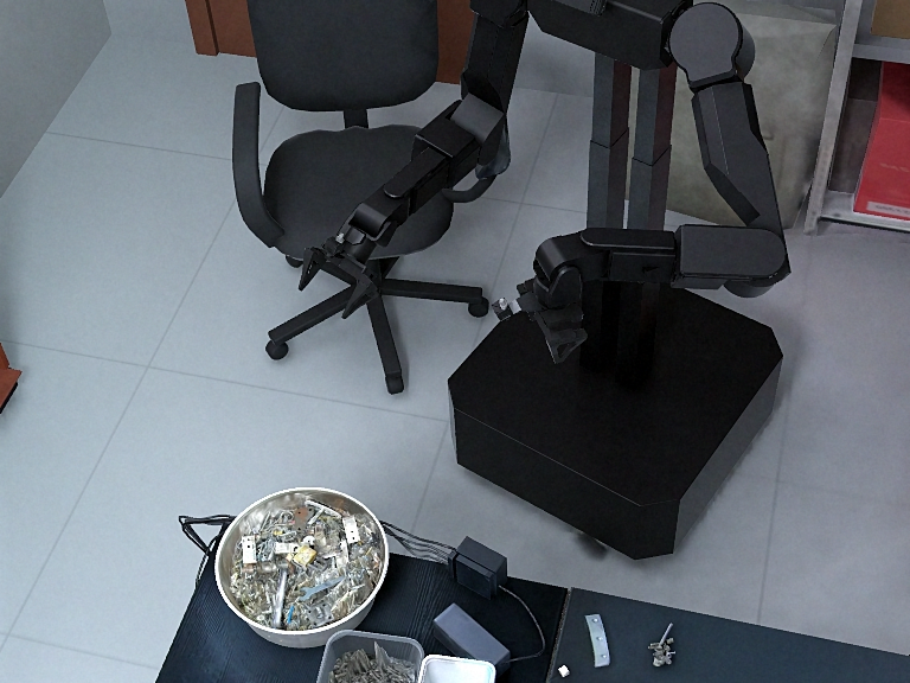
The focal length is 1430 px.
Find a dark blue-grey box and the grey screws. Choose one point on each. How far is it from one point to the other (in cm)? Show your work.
Dark blue-grey box: pixel (473, 634), depth ≈ 224.9 cm
Grey screws: pixel (366, 668), depth ≈ 225.2 cm
Difference across the image ≈ 17.6 cm
Depth difference = 225.2 − 224.9 = 0.3 cm
Straight-line distance = √(difference across the image² + depth difference²) = √(17.6² + 0.3²) = 17.6 cm
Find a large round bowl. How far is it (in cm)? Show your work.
Location: (226, 572)
Edges: (246, 622), (363, 505)
Apparent size = √((363 − 246)² + (622 − 505)²) = 165 px
Actual size ≈ 27.8 cm
Distance = focal length × actual size / apparent size = 1430 × 27.8 / 165 = 240.9 cm
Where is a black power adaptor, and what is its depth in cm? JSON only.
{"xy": [473, 556], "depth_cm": 231.9}
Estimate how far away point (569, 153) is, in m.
4.15
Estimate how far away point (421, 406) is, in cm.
355.6
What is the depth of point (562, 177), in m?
4.09
